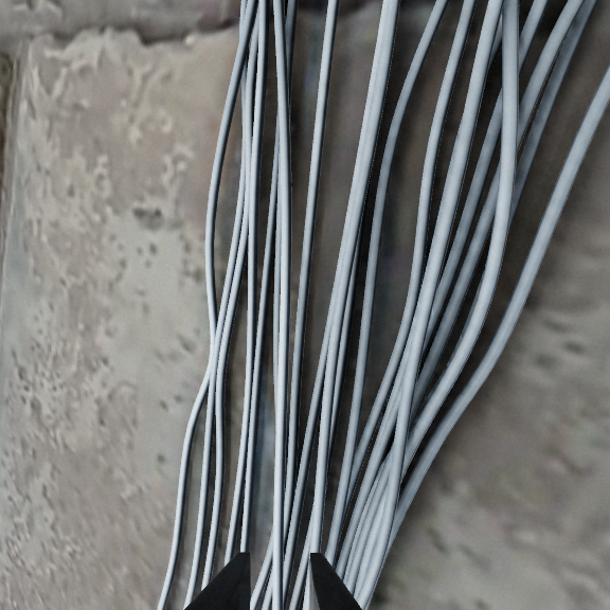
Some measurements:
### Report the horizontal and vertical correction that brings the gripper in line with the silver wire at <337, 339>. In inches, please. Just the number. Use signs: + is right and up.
(0.6, 2.1)

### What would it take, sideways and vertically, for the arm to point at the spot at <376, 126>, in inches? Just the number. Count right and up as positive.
(1.0, 4.5)

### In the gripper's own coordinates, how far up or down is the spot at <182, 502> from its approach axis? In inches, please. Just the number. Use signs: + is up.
-0.9

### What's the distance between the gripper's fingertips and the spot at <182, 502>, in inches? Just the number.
3.3

